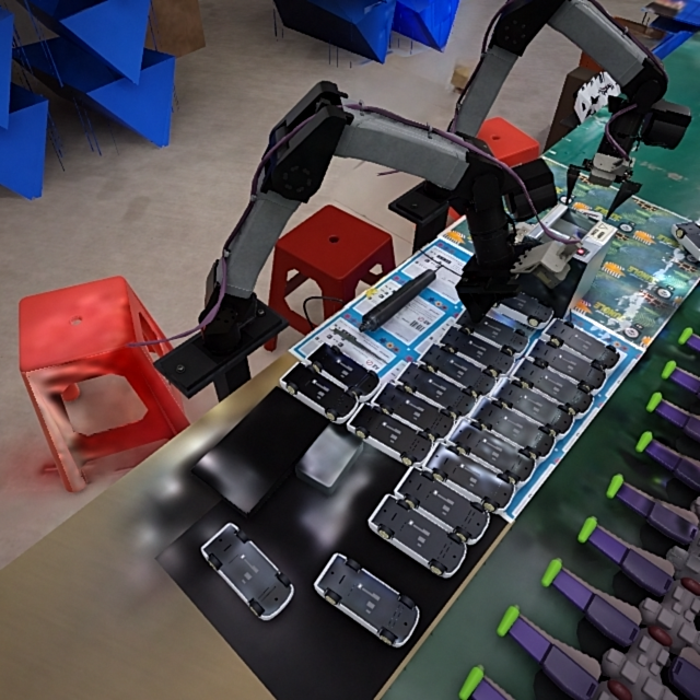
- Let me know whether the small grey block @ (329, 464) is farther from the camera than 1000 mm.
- No.
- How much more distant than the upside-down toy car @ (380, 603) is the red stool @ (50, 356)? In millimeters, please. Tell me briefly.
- Roughly 623 mm.
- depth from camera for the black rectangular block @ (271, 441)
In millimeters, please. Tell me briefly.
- Estimated at 838 mm.
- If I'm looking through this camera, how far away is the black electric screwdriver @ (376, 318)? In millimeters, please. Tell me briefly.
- It's about 986 mm away.
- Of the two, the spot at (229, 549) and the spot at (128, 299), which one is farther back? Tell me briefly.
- That would be the spot at (128, 299).
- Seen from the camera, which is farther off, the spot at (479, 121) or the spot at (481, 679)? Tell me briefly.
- I think the spot at (479, 121).
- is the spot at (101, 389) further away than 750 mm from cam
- Yes.
